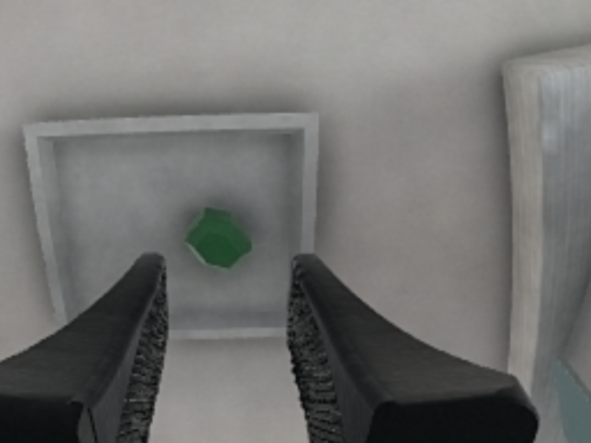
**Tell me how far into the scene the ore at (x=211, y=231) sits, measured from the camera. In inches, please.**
5.7

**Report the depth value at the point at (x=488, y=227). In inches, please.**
6.9

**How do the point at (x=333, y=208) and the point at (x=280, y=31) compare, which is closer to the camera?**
point at (x=280, y=31)

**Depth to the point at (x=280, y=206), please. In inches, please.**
6.3

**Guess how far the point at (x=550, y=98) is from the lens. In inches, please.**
5.3

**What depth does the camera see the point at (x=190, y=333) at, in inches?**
6.6

